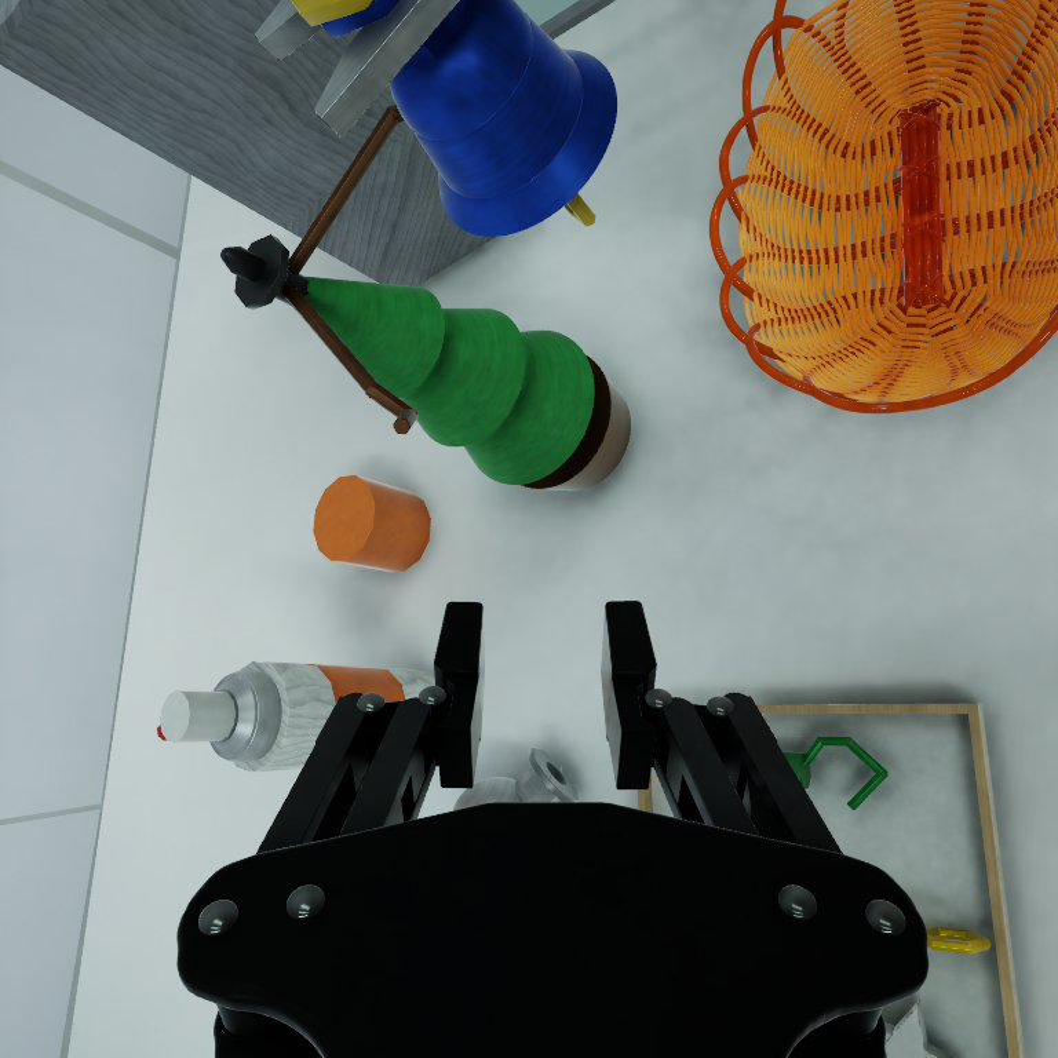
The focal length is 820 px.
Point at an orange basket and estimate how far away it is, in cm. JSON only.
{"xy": [901, 376], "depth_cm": 27.9}
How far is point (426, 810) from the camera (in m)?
0.387
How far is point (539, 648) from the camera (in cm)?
36.6
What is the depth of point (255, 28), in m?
0.294
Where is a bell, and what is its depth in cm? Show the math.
Location: (531, 143)
Edges: (403, 118), (615, 118)
Size in the image = 615 - 403 = 212 px
Real size: about 3.9 cm
Distance = focal length * real size / size in the image = 820 * 3.9 / 212 = 15.1 cm
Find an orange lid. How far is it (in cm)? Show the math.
Location: (387, 540)
Edges: (315, 513), (429, 534)
Size in the image = sqrt((429 - 315)^2 + (534 - 513)^2) = 116 px
Real size: about 5.7 cm
Distance = focal length * real size / size in the image = 820 * 5.7 / 116 = 40.3 cm
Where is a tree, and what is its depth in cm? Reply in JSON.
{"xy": [437, 369], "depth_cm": 27.5}
